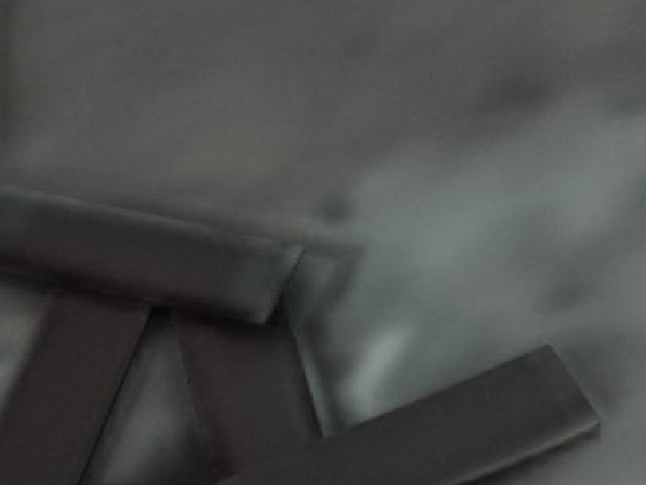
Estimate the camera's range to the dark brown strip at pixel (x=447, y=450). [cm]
Roughly 81.4 cm.
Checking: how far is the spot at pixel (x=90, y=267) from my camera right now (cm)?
Roughly 85.3 cm.
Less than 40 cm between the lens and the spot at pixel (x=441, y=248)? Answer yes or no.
No.
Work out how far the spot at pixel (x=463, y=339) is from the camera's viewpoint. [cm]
Roughly 83.3 cm.
